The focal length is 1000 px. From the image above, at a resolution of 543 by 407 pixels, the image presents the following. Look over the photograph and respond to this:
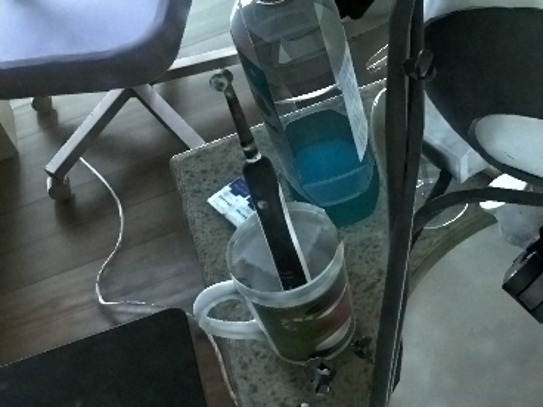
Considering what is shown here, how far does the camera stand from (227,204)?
0.94 metres

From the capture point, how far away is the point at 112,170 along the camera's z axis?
2.33 m

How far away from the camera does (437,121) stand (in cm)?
40.3

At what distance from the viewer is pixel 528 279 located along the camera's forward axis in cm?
47.4

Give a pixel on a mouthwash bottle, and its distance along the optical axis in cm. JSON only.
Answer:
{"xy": [291, 68], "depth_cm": 76.7}

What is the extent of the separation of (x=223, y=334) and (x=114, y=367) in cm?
25.2

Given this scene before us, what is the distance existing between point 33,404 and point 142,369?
0.11 m

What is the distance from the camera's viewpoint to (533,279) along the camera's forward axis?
0.48 metres

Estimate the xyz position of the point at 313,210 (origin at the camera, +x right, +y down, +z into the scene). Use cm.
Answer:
(3.3, 0.5, 77.8)

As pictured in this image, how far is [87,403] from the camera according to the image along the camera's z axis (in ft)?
3.18

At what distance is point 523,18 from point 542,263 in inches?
9.24

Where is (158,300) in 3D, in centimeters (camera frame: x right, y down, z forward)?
(-22.7, 19.6, 201.3)

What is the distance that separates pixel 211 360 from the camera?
187.3 cm

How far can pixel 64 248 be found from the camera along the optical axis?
218.6 cm
